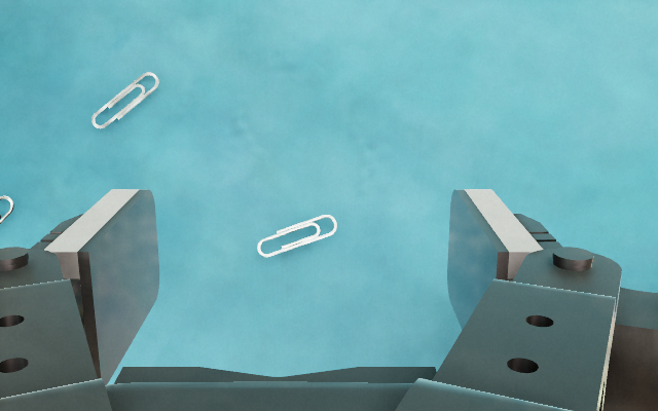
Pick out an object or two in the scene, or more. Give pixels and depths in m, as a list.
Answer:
- loose paper clip (120,114): 0.258 m

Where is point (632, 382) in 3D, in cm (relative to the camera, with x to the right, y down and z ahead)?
(3.7, 2.2, 9.1)

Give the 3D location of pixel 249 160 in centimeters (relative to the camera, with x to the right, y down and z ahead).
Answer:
(-2.7, -1.5, 25.4)

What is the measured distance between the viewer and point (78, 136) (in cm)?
26.0

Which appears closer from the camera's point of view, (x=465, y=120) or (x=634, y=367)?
(x=634, y=367)

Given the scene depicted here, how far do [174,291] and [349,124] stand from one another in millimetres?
82

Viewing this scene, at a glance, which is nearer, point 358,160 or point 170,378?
point 170,378

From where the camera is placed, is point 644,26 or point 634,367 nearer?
point 634,367

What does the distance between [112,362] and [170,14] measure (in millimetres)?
180

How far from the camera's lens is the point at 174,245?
0.251 m

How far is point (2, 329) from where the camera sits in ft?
0.215

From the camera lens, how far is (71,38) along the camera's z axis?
0.873ft

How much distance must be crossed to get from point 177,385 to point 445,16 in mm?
216

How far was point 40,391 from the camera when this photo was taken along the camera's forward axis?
5.1cm

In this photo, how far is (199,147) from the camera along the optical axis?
10.09 inches

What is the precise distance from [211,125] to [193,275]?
0.052 meters

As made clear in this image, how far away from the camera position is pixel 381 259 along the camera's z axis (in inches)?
9.68

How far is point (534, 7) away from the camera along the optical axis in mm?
258
